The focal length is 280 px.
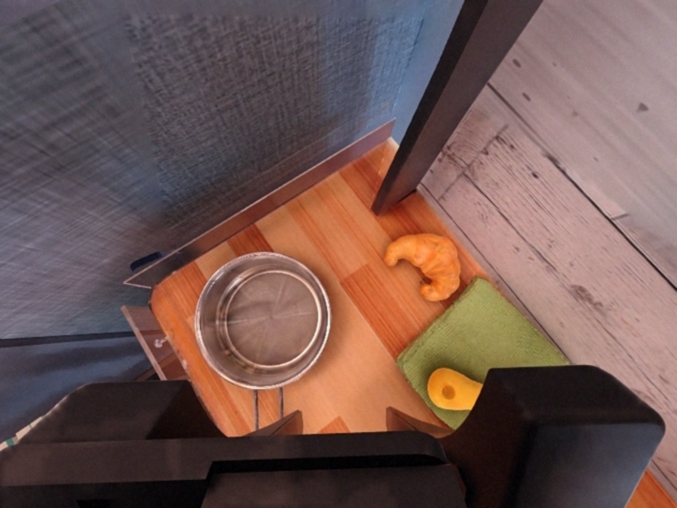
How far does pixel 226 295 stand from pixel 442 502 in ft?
0.75

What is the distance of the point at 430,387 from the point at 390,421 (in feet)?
0.29

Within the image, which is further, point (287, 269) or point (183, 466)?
point (287, 269)

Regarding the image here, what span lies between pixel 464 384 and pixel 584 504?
175mm

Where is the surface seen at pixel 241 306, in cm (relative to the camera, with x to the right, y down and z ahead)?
(-8.0, 4.4, 23.6)

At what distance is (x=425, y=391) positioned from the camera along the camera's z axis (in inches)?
8.60

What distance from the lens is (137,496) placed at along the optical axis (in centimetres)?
3.4

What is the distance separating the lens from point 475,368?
223 mm

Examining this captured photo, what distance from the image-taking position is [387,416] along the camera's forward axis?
0.14 meters

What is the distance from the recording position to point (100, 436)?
1.53 inches

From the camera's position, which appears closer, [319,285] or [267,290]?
[319,285]

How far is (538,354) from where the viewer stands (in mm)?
226

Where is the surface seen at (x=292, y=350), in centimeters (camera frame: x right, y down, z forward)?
(-3.7, 7.8, 22.9)

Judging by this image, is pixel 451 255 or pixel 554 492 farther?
pixel 451 255

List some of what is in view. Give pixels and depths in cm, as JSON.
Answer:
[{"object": "toy knife", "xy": [461, 387], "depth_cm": 20.2}, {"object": "silver metal saucepan", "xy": [244, 314], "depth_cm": 23.4}, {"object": "orange croissant", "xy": [434, 263], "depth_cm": 22.6}]

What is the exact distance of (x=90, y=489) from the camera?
0.108ft

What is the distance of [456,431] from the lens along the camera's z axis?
2.48 inches
